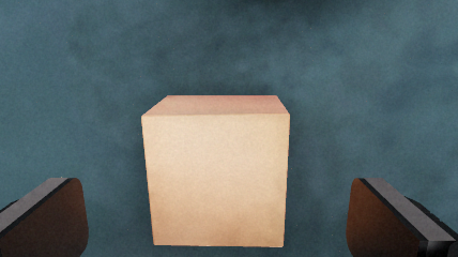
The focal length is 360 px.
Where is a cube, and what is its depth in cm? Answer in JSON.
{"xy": [218, 174], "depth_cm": 12.7}
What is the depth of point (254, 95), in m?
0.165
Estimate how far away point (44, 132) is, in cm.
17.4
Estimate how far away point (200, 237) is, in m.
0.136
